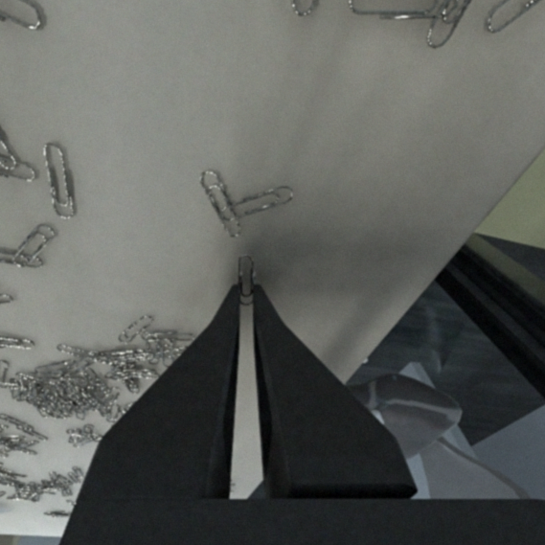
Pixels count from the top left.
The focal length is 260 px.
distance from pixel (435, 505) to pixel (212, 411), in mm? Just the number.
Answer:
35
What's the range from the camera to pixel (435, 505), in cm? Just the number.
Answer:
4.3
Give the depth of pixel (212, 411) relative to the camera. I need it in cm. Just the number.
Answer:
5.1
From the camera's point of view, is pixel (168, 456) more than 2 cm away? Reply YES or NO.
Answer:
YES
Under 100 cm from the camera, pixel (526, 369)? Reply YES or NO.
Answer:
YES
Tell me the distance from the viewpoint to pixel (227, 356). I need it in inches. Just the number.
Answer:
2.6
